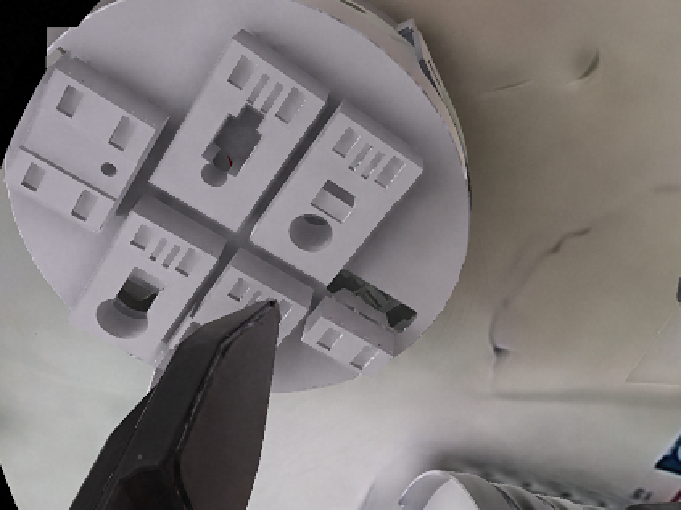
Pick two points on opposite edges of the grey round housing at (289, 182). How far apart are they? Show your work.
Actual size: about 9.7 cm
Edge pixels: (6, 186), (466, 181)
Size in pixels = sqrt((466 - 6)^2 + (186 - 181)^2) = 460 px
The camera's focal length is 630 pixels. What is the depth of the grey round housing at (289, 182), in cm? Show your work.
Distance = focal length * actual size / size in pixels = 630 * 9.7 / 460 = 13.3 cm
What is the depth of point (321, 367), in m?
0.17
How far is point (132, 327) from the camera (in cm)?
15.7
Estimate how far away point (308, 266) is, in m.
0.14
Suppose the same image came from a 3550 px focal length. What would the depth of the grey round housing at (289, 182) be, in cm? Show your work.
Distance = focal length * actual size / size in pixels = 3550 * 9.7 / 460 = 74.9 cm
